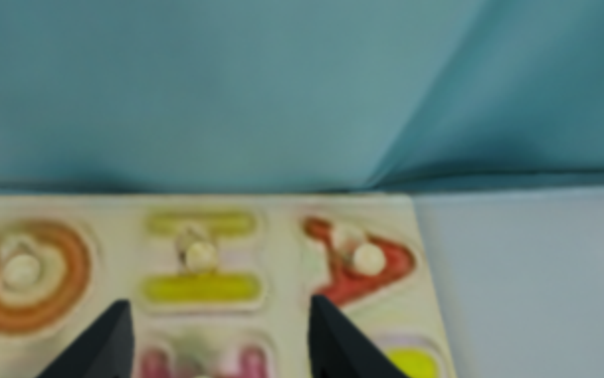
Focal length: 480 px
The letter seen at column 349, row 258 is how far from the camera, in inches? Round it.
About 7in.
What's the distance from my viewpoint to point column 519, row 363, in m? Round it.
0.17m or so.
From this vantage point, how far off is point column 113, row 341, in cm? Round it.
9cm from the camera.
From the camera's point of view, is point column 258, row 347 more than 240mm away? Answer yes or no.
no
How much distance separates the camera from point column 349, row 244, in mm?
It's 171mm away.
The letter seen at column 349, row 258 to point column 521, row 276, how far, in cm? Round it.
roughly 6cm
